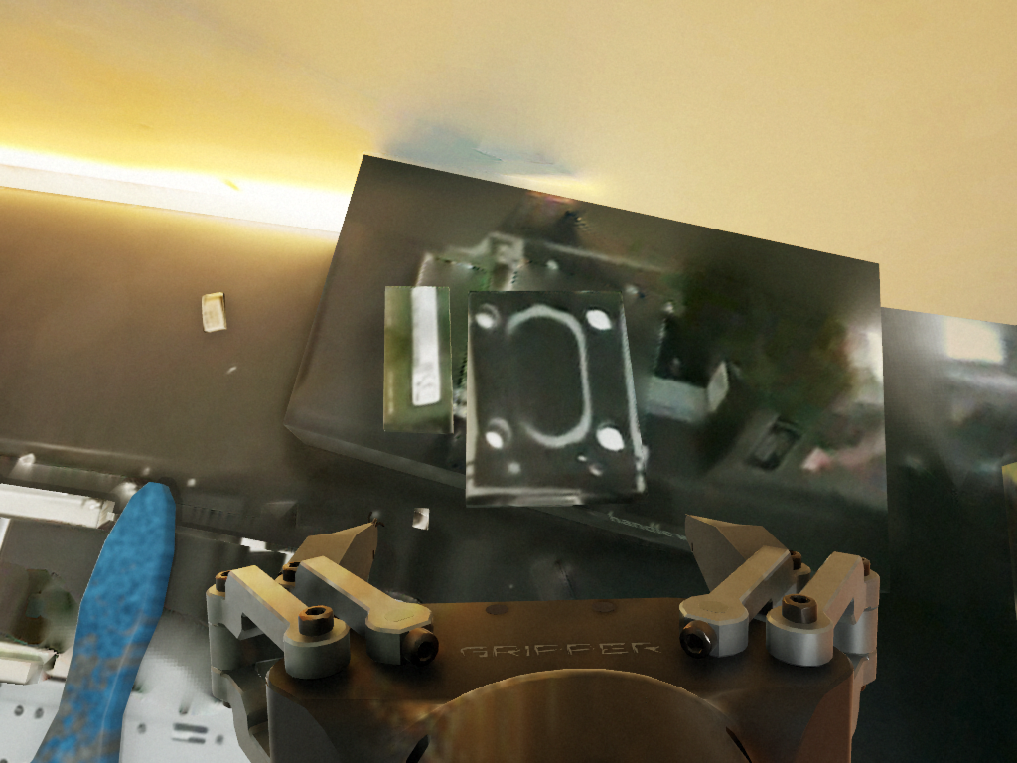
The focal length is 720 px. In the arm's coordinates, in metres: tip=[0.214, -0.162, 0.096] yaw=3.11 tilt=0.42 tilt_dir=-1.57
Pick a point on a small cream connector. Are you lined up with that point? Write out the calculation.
Small cream connector: pixel (211, 322)
Spot straight below the gripper: (524, 546)
Error right in the image: about -0.149 m
Error up in the image: about 0.109 m
Image right, in the arm's axes = (cos(yaw), sin(yaw)) = (cos(3.11), sin(3.11)) = (-1.000, 0.032)
Image up, in the arm's axes = (-sin(yaw), cos(yaw)) = (-0.032, -1.000)
Move = error right * image right + error up * image up = -0.149 * (-1.000, 0.032) + 0.109 * (-0.032, -1.000) = (0.146, -0.114) m
Goal = tip + move = (0.214, -0.162) + (0.146, -0.114) = (0.360, -0.276) m
Length of the move = sqrt(0.146^2 + (-0.114)^2) = 0.185 m
Lined up (within 0.02 m)? 0.185 >= 0.02, so no
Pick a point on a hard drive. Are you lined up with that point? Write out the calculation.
Hard drive: pixel (562, 381)
Spot straight below the gripper: (524, 546)
Error right in the image: about 0.017 m
Error up in the image: about 0.063 m
Image right, in the arm's axes = (cos(yaw), sin(yaw)) = (cos(3.11), sin(3.11)) = (-1.000, 0.032)
Image up, in the arm's axes = (-sin(yaw), cos(yaw)) = (-0.032, -1.000)
Move = error right * image right + error up * image up = 0.017 * (-1.000, 0.032) + 0.063 * (-0.032, -1.000) = (-0.019, -0.062) m
Goal = tip + move = (0.214, -0.162) + (-0.019, -0.062) = (0.195, -0.224) m
Length of the move = sqrt((-0.019)^2 + (-0.062)^2) = 0.065 m
Lined up (within 0.02 m)? 0.065 >= 0.02, so no
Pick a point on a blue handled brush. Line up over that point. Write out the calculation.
Blue handled brush: pixel (112, 598)
Spot straight below the gripper: (524, 546)
Error right in the image: about -0.168 m
Error up in the image: about -0.018 m
Image right, in the arm's axes = (cos(yaw), sin(yaw)) = (cos(3.11), sin(3.11)) = (-1.000, 0.032)
Image up, in the arm's axes = (-sin(yaw), cos(yaw)) = (-0.032, -1.000)
Move = error right * image right + error up * image up = -0.168 * (-1.000, 0.032) + (-0.018) * (-0.032, -1.000) = (0.169, 0.013) m
Goal = tip + move = (0.214, -0.162) + (0.169, 0.013) = (0.383, -0.149) m
Length of the move = sqrt(0.169^2 + 0.013^2) = 0.169 m
Lined up before moving (within 0.02 m)? 0.169 >= 0.02, so no
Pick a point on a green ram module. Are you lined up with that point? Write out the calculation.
Green ram module: pixel (420, 334)
Spot straight below the gripper: (524, 546)
Error right in the image: about -0.043 m
Error up in the image: about 0.086 m
Image right, in the arm's axes = (cos(yaw), sin(yaw)) = (cos(3.11), sin(3.11)) = (-1.000, 0.032)
Image up, in the arm's axes = (-sin(yaw), cos(yaw)) = (-0.032, -1.000)
Move = error right * image right + error up * image up = -0.043 * (-1.000, 0.032) + 0.086 * (-0.032, -1.000) = (0.040, -0.087) m
Goal = tip + move = (0.214, -0.162) + (0.040, -0.087) = (0.254, -0.249) m
Length of the move = sqrt(0.040^2 + (-0.087)^2) = 0.096 m
Lined up (within 0.02 m)? 0.096 >= 0.02, so no
